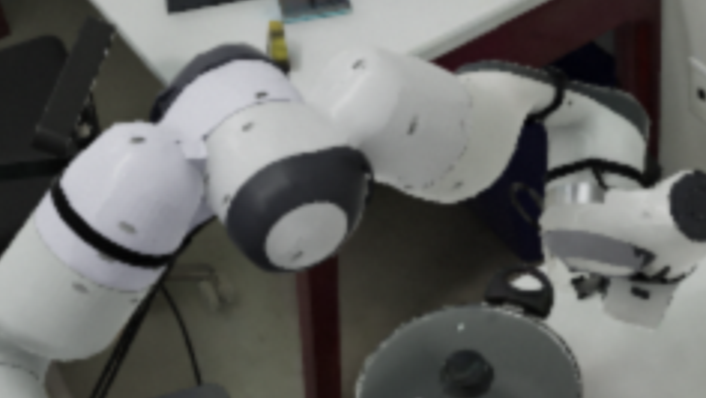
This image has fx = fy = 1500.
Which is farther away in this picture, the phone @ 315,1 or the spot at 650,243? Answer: phone @ 315,1
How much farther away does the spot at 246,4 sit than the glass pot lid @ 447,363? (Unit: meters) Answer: 0.76
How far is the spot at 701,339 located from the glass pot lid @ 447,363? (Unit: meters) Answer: 0.36
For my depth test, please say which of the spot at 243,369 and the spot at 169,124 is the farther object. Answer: spot at 243,369
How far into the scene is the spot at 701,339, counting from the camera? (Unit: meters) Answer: 1.78
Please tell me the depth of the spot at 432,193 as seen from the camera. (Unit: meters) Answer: 1.28
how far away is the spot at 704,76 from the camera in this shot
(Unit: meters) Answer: 2.46
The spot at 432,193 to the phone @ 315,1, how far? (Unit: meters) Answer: 1.10
